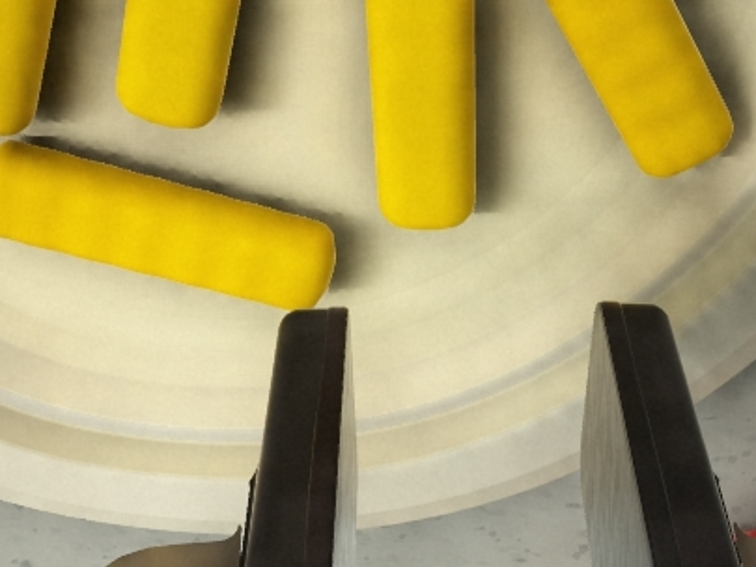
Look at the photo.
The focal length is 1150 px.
How far in front of the end effector tip, along its axis, is the yellow toy chip at (626, 56)? Round it. 4 cm
How far in front of the end effector tip, along its axis, is the spot at pixel (566, 114)? Round it. 5 cm
How far in front of the end effector tip, along its axis, is the spot at pixel (704, 103)? Round it. 4 cm
For this frame, decide whether the end effector is aligned with the yellow toy chip at (626, 56) to within 1 cm. Write 1 for yes and 0 for no. 0
